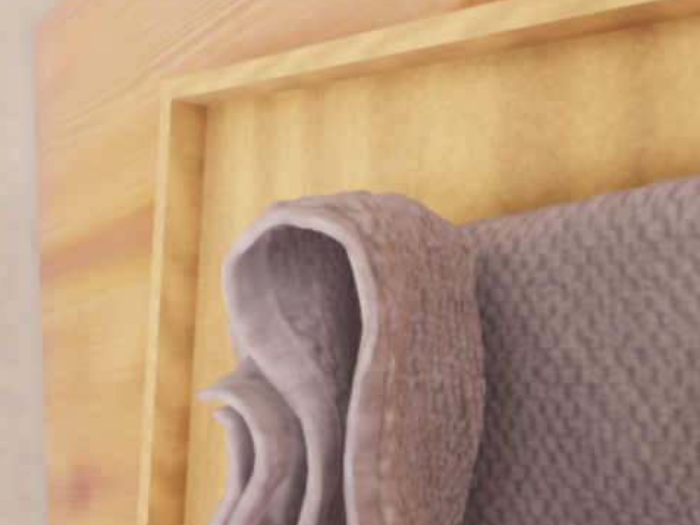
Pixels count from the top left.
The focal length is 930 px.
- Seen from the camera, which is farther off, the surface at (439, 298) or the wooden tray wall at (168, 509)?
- The wooden tray wall at (168, 509).
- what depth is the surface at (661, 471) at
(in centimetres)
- 20.1 centimetres.
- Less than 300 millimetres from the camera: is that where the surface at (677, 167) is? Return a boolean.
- True
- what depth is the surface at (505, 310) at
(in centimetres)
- 23.2 centimetres.
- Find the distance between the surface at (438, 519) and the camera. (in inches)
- 8.2 inches.
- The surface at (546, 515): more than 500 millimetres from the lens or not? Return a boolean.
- False
